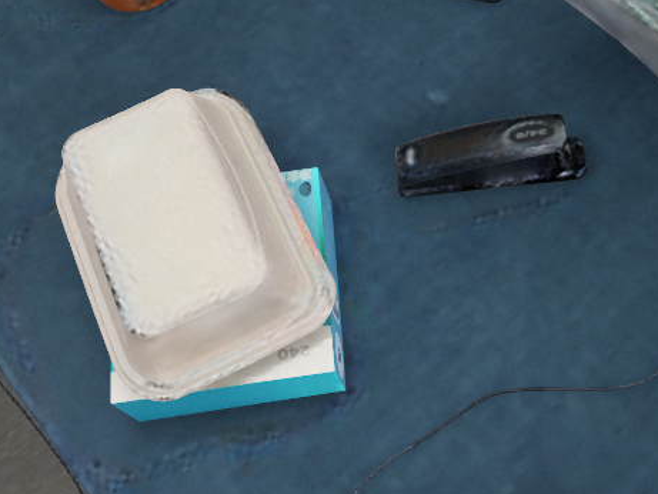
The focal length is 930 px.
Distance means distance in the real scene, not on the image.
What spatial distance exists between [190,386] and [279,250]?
9.5cm

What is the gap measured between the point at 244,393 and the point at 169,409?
5.3 centimetres

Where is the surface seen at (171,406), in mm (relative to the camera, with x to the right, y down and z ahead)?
(-100, 101, 585)

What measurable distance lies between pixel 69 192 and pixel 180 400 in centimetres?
14.9

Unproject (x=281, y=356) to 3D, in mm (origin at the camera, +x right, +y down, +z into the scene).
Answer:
(-29, 66, 561)

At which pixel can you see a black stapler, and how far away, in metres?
(437, 166), 0.616 metres

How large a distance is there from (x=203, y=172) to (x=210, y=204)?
0.022m

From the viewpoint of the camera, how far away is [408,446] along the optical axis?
1.894 feet

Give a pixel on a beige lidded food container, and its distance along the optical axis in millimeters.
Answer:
[156, 257], 523 millimeters

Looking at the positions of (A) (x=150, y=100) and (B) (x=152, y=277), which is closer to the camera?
(B) (x=152, y=277)

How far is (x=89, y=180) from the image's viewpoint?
55.0 cm

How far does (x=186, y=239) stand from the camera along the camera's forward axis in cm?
52.5

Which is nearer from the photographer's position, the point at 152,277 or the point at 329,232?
the point at 152,277

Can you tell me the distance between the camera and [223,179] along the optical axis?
536mm

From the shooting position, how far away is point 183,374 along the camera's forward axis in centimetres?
53.9

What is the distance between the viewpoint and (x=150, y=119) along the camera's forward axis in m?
0.560

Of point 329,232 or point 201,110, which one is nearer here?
point 201,110

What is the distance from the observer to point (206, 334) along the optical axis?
52.3cm

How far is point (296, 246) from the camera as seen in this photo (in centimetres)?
55.8
